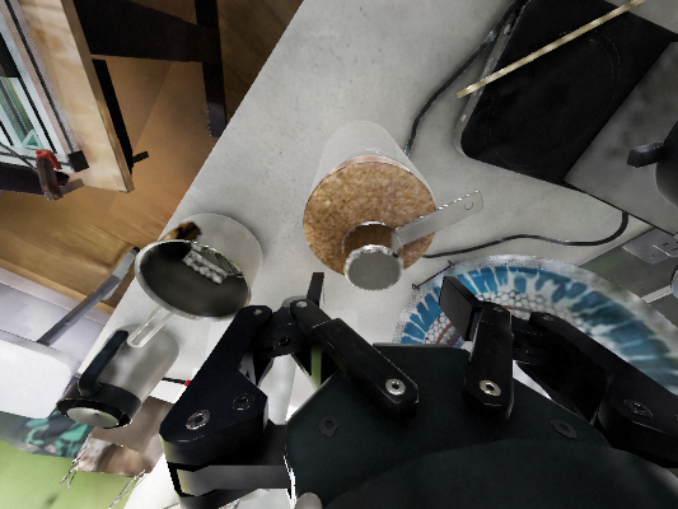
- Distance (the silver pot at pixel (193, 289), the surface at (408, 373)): 498 mm.
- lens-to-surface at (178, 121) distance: 1190 mm.
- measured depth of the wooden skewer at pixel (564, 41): 263 mm.
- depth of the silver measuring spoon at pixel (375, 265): 191 mm.
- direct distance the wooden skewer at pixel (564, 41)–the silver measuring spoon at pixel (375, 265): 326 mm.
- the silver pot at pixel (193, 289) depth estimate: 481 mm.
